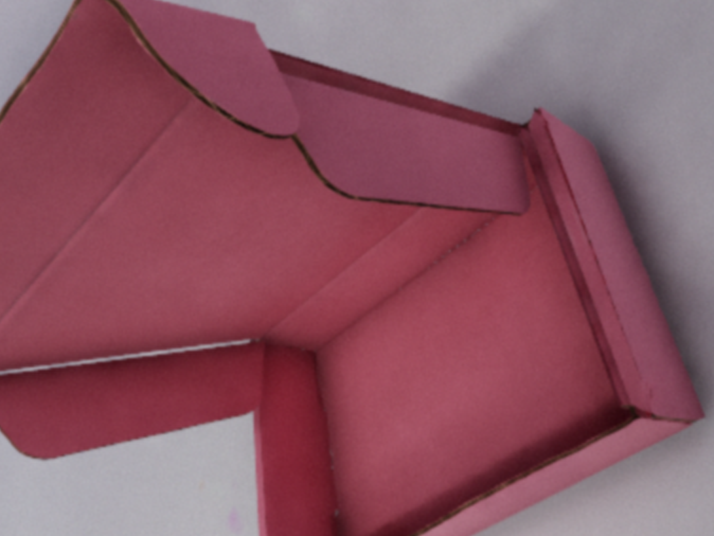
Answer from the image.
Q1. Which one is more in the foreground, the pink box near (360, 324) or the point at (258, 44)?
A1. point at (258, 44)

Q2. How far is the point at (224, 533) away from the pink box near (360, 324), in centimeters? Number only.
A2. 9.6

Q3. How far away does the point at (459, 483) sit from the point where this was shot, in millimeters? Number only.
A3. 187

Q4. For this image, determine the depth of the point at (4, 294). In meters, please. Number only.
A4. 0.156

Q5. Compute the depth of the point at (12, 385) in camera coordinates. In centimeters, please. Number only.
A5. 18.7

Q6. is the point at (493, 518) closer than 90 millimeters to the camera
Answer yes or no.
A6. No

